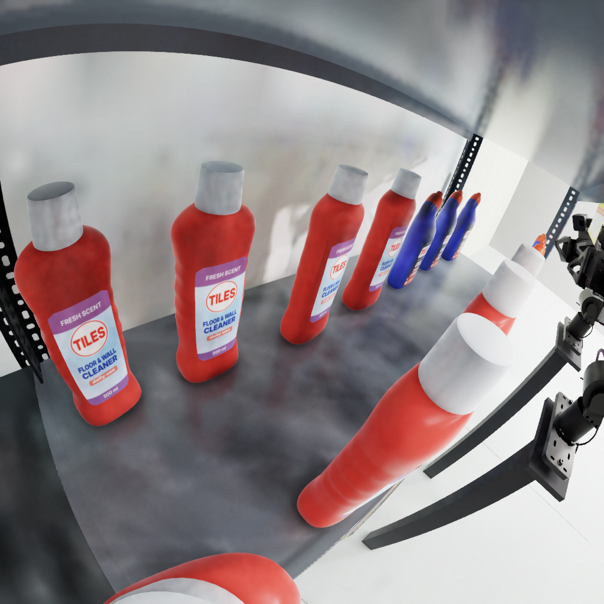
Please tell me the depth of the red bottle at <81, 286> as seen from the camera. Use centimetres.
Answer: 18.6
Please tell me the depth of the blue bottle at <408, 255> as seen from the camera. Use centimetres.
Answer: 58.4
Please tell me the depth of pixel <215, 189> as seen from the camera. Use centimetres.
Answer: 22.5
